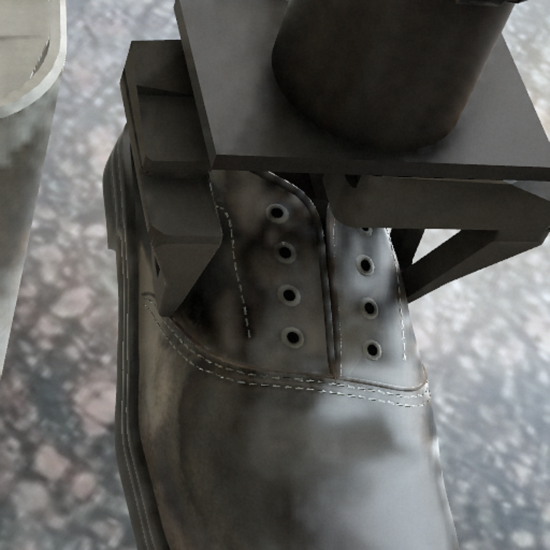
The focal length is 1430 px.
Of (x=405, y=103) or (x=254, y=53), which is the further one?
(x=254, y=53)

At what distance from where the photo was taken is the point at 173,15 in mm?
905

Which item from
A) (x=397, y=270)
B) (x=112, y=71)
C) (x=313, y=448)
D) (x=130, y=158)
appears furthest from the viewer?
(x=112, y=71)

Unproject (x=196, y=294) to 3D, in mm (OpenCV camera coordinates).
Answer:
(-25, 6, 457)

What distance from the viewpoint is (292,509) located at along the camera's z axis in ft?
1.38

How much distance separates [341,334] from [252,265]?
0.116ft

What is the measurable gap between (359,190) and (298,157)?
1.01 inches

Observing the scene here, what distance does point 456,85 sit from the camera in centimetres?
38.0

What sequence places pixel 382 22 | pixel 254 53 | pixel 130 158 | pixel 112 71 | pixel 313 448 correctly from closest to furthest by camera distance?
pixel 382 22, pixel 254 53, pixel 313 448, pixel 130 158, pixel 112 71

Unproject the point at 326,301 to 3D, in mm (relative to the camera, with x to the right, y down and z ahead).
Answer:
(16, 8, 450)

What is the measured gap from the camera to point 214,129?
1.244 ft

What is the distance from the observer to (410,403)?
1.489ft

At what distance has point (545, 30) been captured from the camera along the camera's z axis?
1003 mm

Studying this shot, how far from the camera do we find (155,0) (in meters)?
0.91

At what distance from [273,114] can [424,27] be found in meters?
0.05

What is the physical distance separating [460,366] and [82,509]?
231 millimetres

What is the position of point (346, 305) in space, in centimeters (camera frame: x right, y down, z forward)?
(2.3, 1.0, 45.3)

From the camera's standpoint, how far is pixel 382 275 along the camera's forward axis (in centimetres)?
46.2

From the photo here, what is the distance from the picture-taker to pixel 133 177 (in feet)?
1.72

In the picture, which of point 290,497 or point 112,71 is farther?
point 112,71

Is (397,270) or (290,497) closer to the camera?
(290,497)

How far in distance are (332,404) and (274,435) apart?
0.84 inches

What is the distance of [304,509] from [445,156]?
112mm
